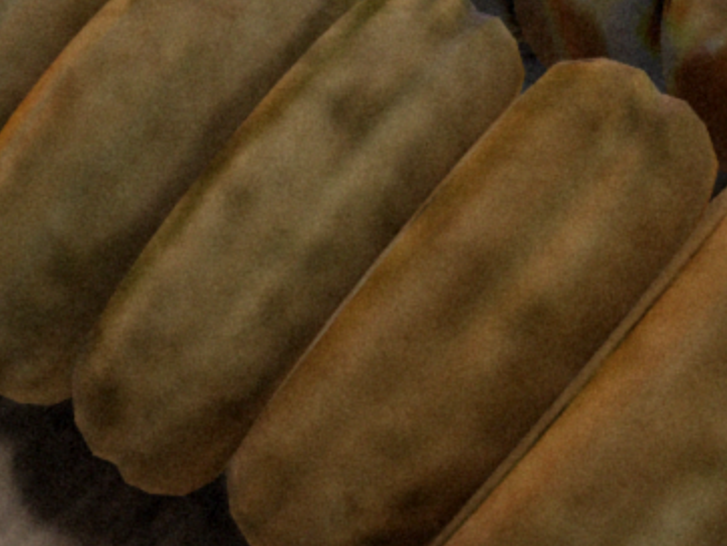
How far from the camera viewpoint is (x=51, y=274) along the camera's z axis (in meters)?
0.173

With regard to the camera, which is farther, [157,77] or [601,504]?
[157,77]

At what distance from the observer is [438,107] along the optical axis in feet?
0.554

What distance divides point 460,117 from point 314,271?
0.099 feet

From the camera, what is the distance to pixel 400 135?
0.165 meters

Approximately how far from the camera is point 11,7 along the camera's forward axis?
0.183m

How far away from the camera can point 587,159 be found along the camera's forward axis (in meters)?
0.158

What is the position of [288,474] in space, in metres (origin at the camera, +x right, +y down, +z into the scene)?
(-0.010, 0.027, 0.163)

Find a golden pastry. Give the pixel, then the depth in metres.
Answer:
[406,344], 0.152 metres

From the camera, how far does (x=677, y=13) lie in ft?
0.665

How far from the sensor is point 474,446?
0.504 feet

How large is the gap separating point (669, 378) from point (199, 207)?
0.209 feet

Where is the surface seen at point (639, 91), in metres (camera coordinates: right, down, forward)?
(0.037, -0.024, 0.171)

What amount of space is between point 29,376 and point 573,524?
9.0 centimetres

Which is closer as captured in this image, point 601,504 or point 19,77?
point 601,504

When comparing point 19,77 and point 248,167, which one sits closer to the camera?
point 248,167

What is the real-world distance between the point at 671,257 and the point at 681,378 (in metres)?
0.028

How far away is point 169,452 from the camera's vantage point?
176mm
